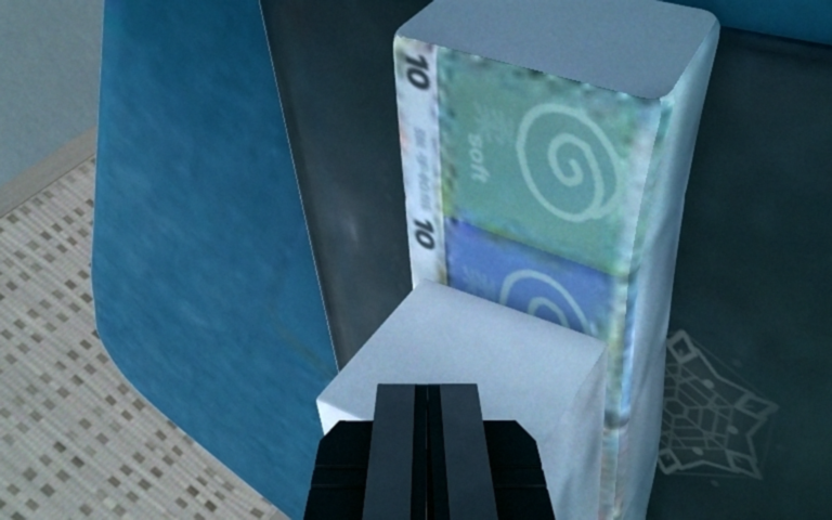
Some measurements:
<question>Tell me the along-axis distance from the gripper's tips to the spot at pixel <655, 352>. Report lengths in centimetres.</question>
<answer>15.0 cm.</answer>
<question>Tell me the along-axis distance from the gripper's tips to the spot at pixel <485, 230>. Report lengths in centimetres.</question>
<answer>13.2 cm.</answer>
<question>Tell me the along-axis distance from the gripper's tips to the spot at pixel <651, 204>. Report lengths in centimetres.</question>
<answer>10.7 cm.</answer>
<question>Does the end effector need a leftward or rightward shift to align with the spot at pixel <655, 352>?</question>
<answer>Right.</answer>
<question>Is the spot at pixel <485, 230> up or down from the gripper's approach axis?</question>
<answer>Down.</answer>
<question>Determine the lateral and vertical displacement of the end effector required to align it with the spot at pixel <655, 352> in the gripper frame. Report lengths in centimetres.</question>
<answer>Right by 7.2 cm and down by 5.9 cm.</answer>
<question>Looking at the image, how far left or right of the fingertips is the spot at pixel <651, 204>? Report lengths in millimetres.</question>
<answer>Right by 55 mm.</answer>
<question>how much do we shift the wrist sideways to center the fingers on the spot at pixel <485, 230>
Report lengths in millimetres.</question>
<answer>Right by 18 mm.</answer>
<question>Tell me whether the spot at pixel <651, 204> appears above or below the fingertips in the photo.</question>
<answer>Above.</answer>
